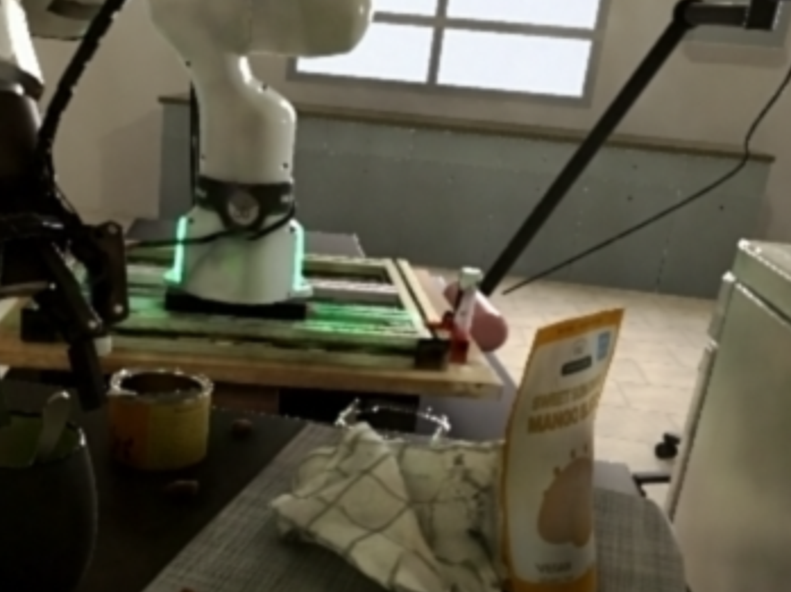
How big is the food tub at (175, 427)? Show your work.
Physical size ≈ 8.2 cm
Edge pixels: (109, 419), (208, 419)
Size in the image = 208 - 109 = 99 px
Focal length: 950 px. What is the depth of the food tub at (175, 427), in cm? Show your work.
Depth = focal length * physical size / size in the image = 950 * 8.2 / 99 = 78.7 cm
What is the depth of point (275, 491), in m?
0.756
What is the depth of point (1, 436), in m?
0.599
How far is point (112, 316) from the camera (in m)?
0.533
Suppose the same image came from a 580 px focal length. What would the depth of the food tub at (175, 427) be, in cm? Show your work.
Depth = focal length * physical size / size in the image = 580 * 8.2 / 99 = 48.0 cm
